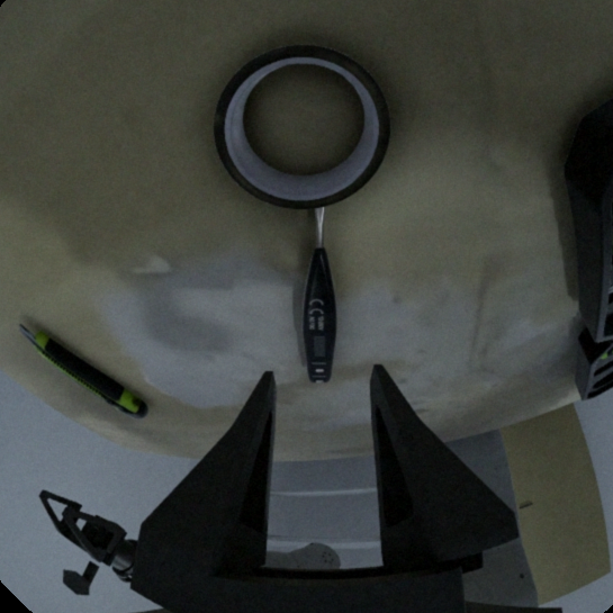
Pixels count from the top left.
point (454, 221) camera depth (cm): 10.8
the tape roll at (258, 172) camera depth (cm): 8.7
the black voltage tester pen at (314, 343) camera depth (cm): 15.2
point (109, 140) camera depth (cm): 8.3
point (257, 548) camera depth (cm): 7.6
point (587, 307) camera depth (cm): 11.4
